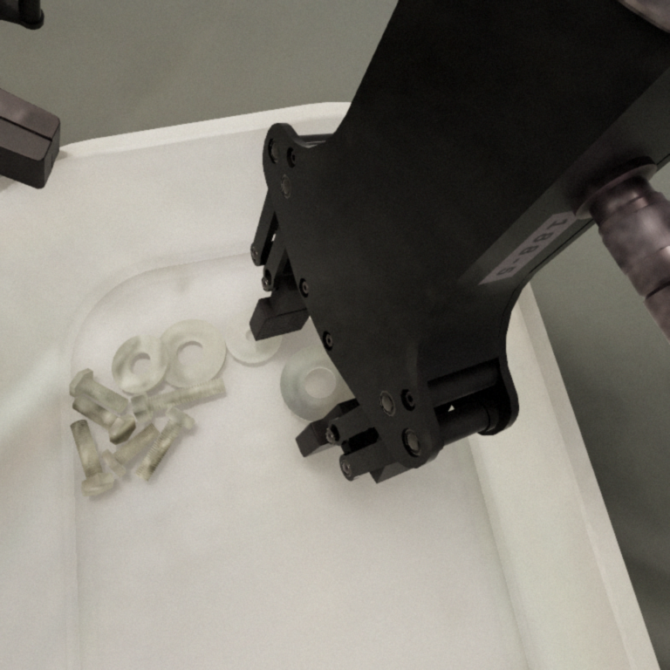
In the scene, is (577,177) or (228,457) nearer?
(577,177)

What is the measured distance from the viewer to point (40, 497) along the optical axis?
0.570 feet

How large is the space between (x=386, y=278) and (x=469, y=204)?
0.028m

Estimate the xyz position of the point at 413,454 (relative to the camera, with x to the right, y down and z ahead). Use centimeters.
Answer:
(1.7, 2.5, 11.8)

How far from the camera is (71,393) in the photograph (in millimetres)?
196

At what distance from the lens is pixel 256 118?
0.166 metres

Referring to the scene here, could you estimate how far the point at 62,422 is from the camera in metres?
0.194

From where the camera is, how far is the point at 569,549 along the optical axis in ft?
0.451

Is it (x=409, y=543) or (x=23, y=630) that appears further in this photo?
(x=409, y=543)

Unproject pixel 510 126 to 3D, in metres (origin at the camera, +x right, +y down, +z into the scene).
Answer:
(0.024, -0.029, 0.076)

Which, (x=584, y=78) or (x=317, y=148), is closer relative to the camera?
(x=584, y=78)

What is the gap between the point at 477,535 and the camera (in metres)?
0.185

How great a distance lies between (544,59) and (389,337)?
5.9 centimetres

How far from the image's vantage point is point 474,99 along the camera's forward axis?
0.081 m

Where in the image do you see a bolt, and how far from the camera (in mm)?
(144, 414), 191 mm

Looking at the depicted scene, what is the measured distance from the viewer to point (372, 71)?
99 mm

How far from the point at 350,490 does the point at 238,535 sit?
0.133 feet

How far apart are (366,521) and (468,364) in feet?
0.306
